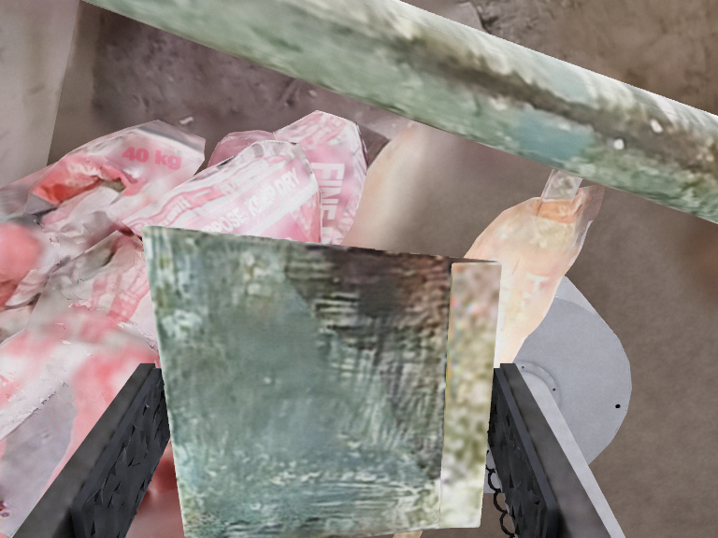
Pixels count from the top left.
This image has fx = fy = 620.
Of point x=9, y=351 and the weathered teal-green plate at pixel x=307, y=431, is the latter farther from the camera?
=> no
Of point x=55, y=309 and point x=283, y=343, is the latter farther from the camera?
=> no
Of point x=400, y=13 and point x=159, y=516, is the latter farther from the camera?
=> yes
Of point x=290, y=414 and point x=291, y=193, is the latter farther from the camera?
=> yes
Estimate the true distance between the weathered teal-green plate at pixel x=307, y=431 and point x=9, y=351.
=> They're about 33.4 inches apart.
